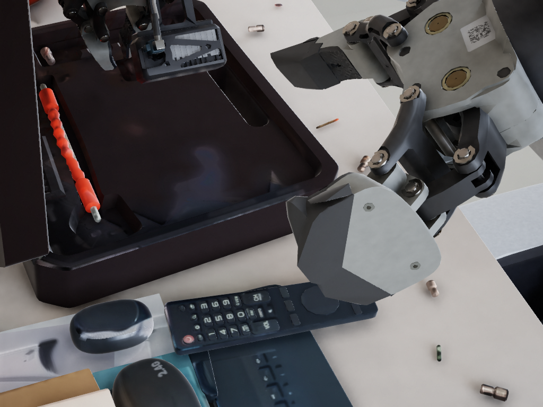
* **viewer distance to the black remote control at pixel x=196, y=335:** 85cm.
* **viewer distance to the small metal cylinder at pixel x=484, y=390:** 86cm.
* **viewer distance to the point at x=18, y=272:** 91cm.
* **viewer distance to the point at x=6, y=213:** 80cm.
